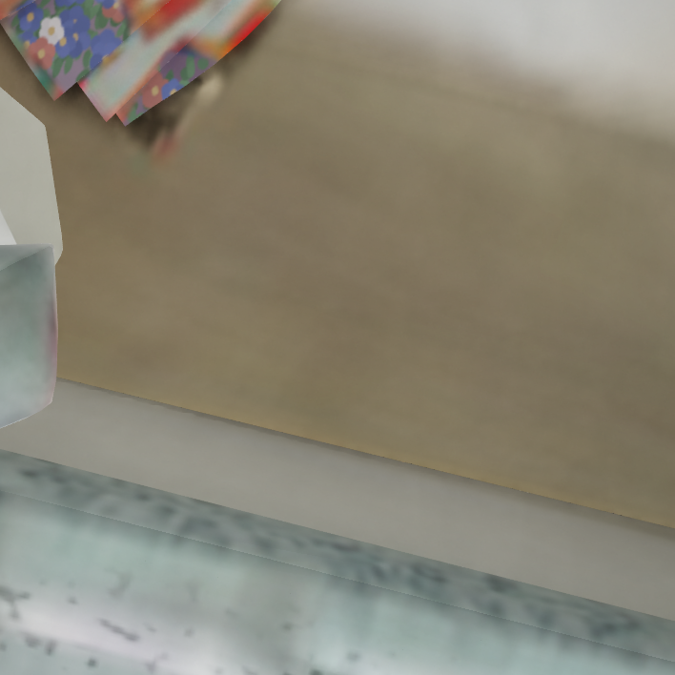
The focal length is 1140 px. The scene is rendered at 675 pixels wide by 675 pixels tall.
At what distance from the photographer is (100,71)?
479mm

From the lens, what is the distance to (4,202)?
264 millimetres

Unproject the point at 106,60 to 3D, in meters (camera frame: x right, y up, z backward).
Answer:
(-0.096, 0.115, -0.477)

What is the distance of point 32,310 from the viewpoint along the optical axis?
0.740 ft

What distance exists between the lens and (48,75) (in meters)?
0.479

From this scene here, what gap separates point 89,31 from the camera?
0.473m

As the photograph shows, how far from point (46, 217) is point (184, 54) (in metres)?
0.211

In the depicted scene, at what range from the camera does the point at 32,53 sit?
0.477m

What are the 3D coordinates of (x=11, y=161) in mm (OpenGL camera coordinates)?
(-78, 42, -275)

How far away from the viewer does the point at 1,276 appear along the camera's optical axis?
0.216m

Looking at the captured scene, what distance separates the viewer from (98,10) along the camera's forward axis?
471 millimetres

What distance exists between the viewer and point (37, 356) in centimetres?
22.6

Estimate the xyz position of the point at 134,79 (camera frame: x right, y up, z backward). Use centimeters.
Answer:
(-8.4, 10.7, -47.8)

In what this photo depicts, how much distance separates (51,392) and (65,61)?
281 millimetres

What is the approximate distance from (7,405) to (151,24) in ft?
0.940
